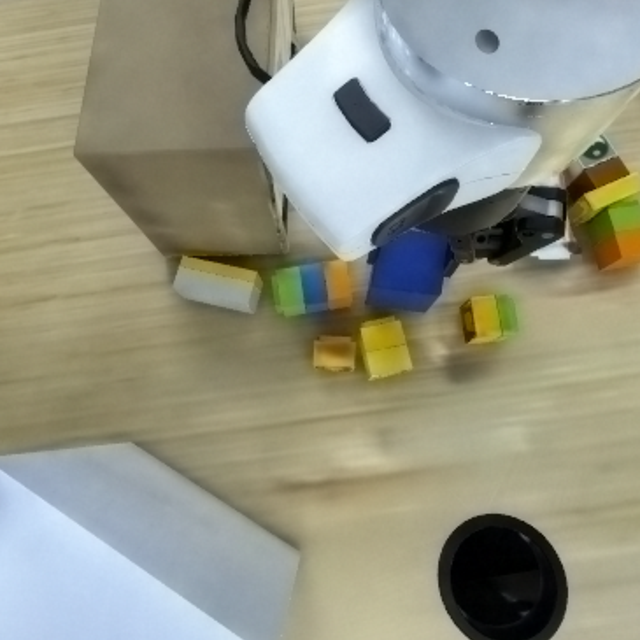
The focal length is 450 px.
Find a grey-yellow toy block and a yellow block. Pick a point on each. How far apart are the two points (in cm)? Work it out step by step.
Grey-yellow toy block: pixel (207, 276), depth ≈ 36.6 cm
Yellow block: pixel (395, 356), depth ≈ 34.4 cm
Difference across the image ≈ 16.1 cm
Depth difference = 36.6 - 34.4 = 2.2 cm
Distance = √(difference across the image² + depth difference²) = √(16.1² + 2.2²) = 16.2 cm
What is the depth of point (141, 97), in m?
0.257
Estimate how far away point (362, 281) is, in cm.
39.3
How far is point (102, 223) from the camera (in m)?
0.418
